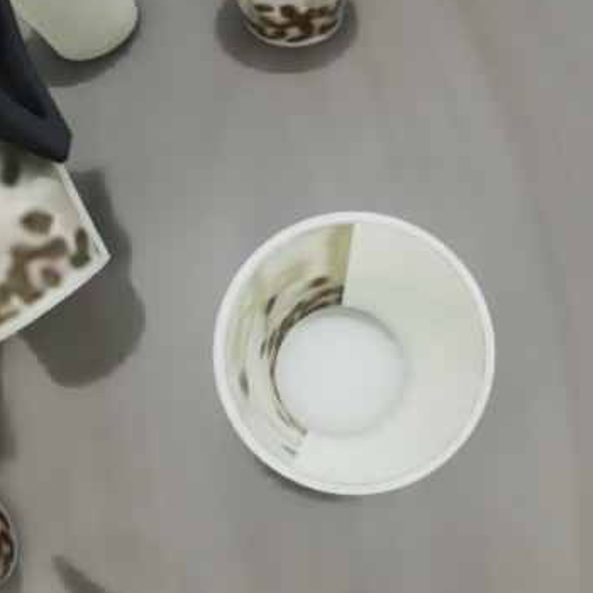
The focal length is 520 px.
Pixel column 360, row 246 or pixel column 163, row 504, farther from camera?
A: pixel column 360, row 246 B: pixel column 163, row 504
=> B: pixel column 163, row 504
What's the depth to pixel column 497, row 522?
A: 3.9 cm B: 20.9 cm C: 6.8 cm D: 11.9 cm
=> B: 20.9 cm
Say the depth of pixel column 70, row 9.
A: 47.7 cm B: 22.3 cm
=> B: 22.3 cm
